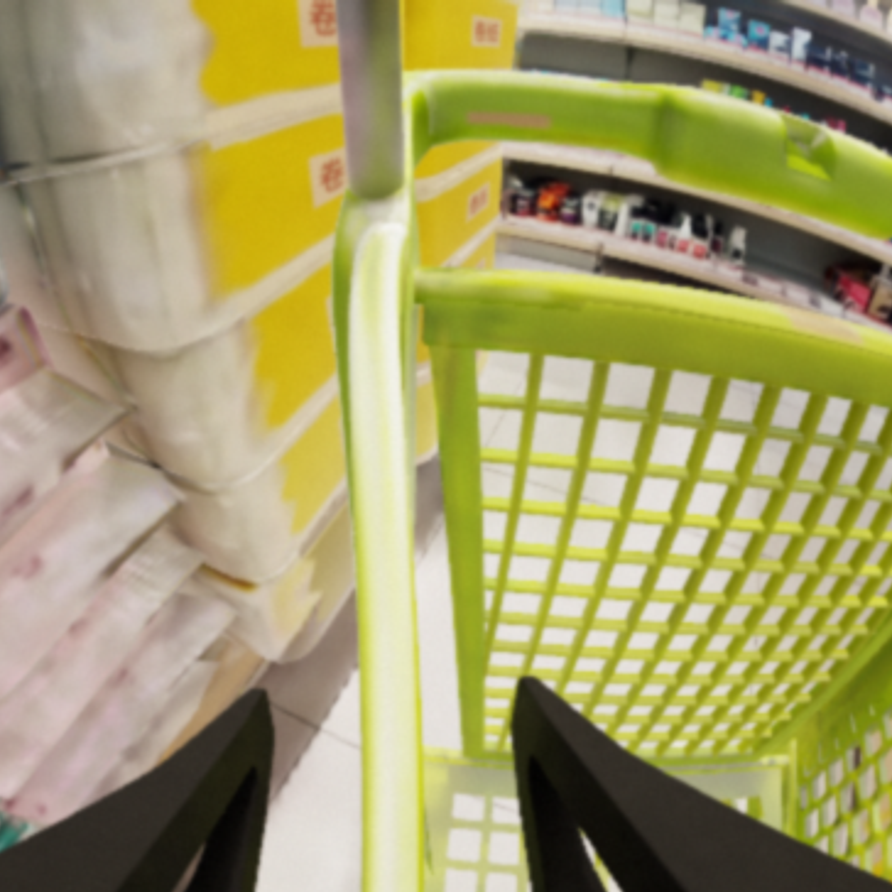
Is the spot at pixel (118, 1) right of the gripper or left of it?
left

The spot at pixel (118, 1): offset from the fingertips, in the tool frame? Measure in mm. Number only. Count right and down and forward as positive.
(-132, -227, 163)

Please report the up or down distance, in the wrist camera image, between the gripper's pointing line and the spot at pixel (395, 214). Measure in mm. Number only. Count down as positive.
-94

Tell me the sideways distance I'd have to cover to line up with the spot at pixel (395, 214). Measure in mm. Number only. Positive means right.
1

